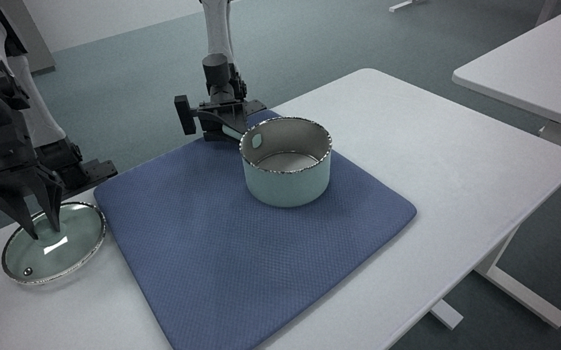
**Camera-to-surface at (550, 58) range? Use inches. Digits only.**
40.1

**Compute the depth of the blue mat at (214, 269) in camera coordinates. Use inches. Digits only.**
21.4

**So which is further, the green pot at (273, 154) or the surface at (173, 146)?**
surface at (173, 146)

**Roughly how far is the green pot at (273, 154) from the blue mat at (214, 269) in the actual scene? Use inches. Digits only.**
11.5

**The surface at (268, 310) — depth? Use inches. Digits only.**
19.2

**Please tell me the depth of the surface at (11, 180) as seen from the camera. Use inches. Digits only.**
20.3

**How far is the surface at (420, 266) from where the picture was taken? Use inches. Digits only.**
21.2

